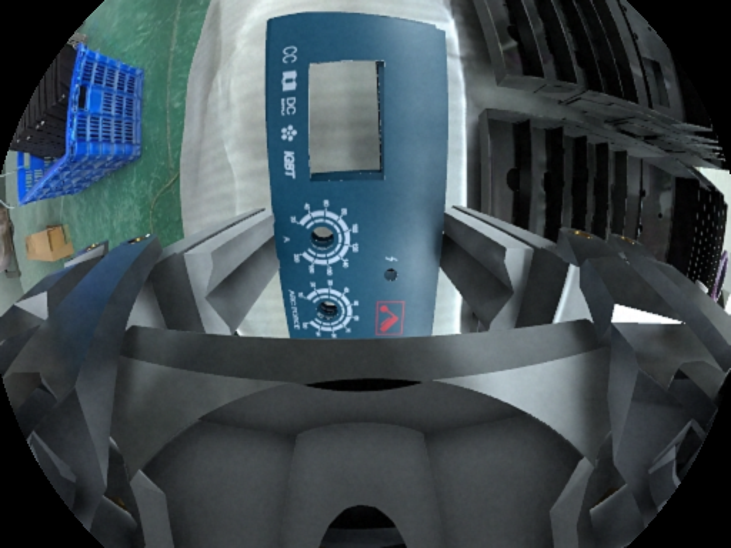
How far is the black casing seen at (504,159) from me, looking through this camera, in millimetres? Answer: Approx. 127 millimetres
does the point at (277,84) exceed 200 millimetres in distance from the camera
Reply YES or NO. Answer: NO
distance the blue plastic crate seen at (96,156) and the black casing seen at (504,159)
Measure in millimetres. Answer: Approx. 1203 millimetres
